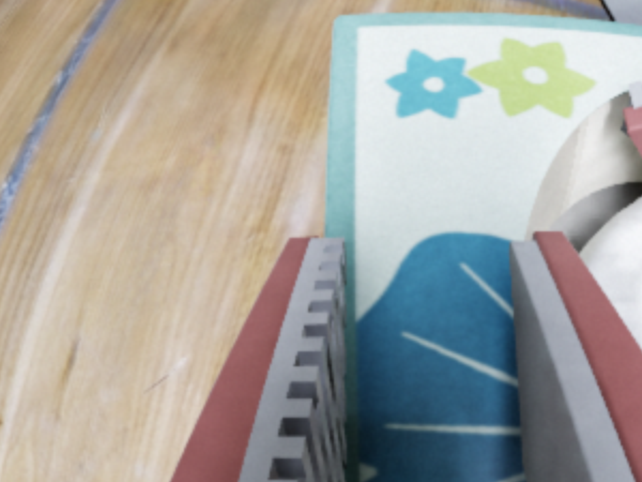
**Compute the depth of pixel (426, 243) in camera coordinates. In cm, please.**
About 6.7 centimetres

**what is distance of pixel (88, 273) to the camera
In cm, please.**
About 40.0 centimetres

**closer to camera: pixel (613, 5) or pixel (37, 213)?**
Pixel (613, 5)

